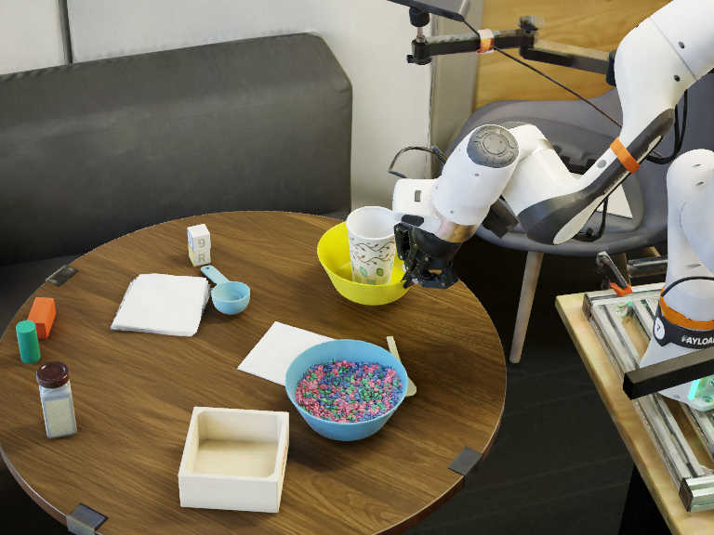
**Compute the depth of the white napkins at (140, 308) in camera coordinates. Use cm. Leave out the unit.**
224

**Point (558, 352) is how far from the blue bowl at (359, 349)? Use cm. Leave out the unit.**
175

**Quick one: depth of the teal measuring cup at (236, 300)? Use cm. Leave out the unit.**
222

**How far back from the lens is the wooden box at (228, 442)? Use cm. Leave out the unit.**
203

